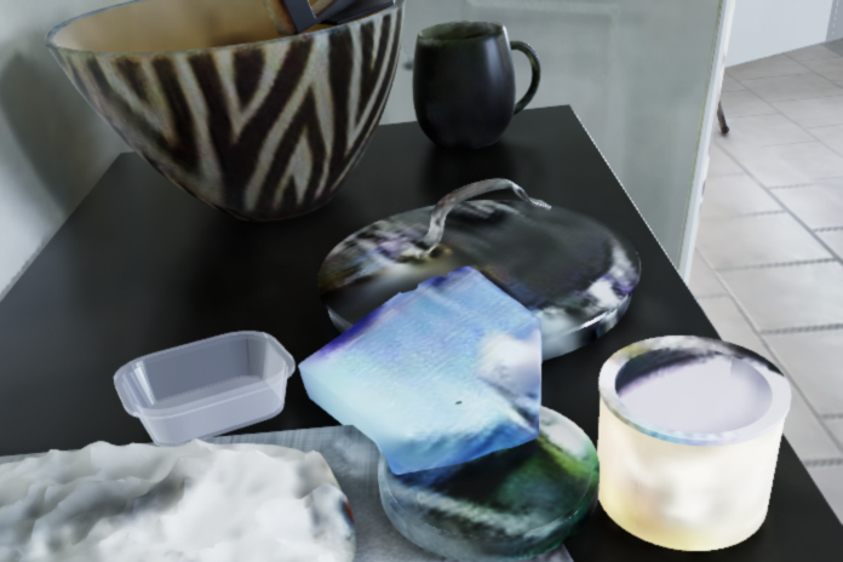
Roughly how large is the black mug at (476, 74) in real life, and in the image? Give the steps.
True size ≈ 12.9 cm
Edges: (476, 20), (476, 148)
Size in the image = 148 - 20 = 128 px
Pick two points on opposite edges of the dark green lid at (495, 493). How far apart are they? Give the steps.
True size ≈ 10.0 cm
Edges: (392, 523), (599, 463)
Size in the image = √((599 - 392)² + (523 - 463)²) = 216 px
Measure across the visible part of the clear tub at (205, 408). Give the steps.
True size ≈ 9.3 cm
Edges: (126, 410), (294, 364)
Size in the image = √((294 - 126)² + (410 - 364)²) = 174 px
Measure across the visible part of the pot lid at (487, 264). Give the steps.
True size ≈ 21.5 cm
Edges: (339, 244), (637, 285)
Size in the image = √((637 - 339)² + (285 - 244)²) = 301 px
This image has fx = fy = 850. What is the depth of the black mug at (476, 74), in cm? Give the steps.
Depth = focal length · true size / size in the image = 850 · 12.9 / 128 = 85.7 cm
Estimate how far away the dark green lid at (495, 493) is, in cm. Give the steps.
Depth = focal length · true size / size in the image = 850 · 10.0 / 216 = 39.4 cm
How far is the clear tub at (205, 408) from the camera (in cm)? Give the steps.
Depth = focal length · true size / size in the image = 850 · 9.3 / 174 = 45.4 cm
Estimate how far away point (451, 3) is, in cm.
109.1
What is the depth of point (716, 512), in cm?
35.9
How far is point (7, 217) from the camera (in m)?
0.697
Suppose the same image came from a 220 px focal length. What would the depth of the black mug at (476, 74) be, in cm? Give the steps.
Depth = focal length · true size / size in the image = 220 · 12.9 / 128 = 22.2 cm
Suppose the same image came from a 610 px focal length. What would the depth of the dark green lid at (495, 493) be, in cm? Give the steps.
Depth = focal length · true size / size in the image = 610 · 10.0 / 216 = 28.2 cm
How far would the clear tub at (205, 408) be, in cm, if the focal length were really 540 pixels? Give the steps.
Depth = focal length · true size / size in the image = 540 · 9.3 / 174 = 28.9 cm
